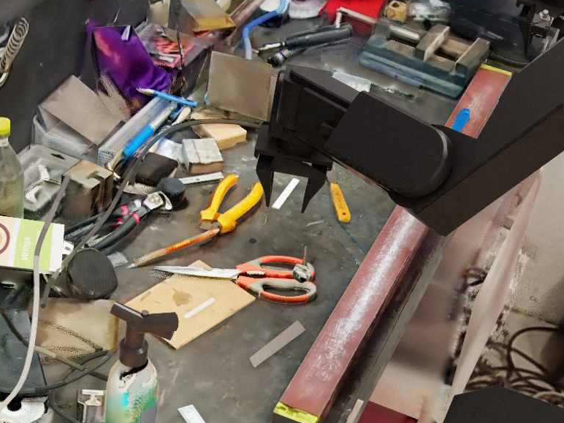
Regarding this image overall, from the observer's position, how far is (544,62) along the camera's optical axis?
154.9 cm

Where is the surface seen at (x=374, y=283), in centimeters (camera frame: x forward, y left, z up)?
(190.7, -12.0, -9.3)

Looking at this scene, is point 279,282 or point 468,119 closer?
point 279,282

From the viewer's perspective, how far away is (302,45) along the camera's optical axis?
2.37 metres

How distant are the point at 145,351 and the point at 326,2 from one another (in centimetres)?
115.1

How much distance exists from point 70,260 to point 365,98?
0.45 m

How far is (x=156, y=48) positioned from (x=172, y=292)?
50.8 cm

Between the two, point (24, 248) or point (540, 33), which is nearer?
point (24, 248)

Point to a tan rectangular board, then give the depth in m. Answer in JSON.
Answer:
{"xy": [178, 300], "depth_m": 1.864}

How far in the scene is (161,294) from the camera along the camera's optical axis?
6.130ft

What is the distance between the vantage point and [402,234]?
6.556 feet

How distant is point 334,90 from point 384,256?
12.11 inches

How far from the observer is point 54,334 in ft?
5.82

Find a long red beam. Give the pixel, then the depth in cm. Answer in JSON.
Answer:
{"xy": [305, 386], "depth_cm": 173.3}

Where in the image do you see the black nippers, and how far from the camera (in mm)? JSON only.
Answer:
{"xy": [161, 203], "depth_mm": 1995}

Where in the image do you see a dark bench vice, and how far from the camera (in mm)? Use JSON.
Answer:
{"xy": [402, 47], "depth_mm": 2404}

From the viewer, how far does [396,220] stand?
202.4 cm

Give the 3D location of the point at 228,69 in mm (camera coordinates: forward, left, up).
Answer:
(2228, 81, 216)

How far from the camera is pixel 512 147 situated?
1.54 meters

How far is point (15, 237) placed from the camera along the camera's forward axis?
6.042 ft
